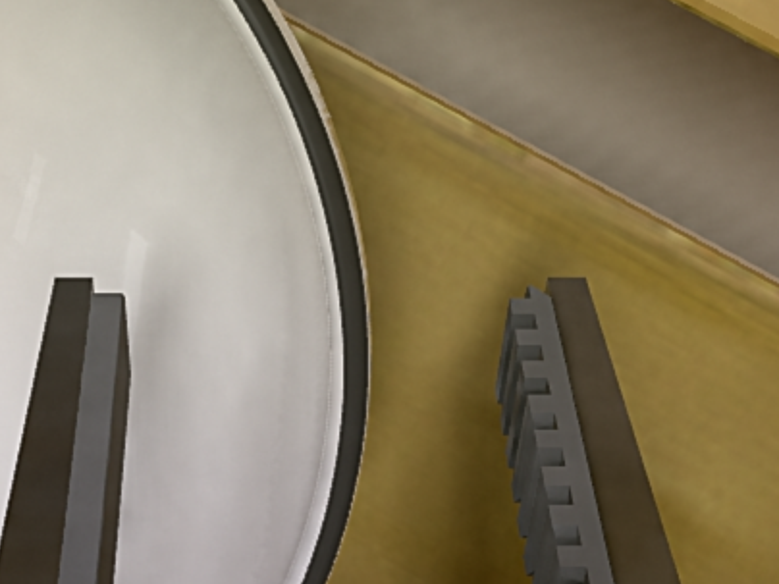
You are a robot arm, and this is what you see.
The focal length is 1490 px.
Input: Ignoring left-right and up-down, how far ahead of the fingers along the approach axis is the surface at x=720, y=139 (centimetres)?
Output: 10.3 centimetres ahead.
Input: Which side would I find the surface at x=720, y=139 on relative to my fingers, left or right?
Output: It's right for the surface at x=720, y=139.
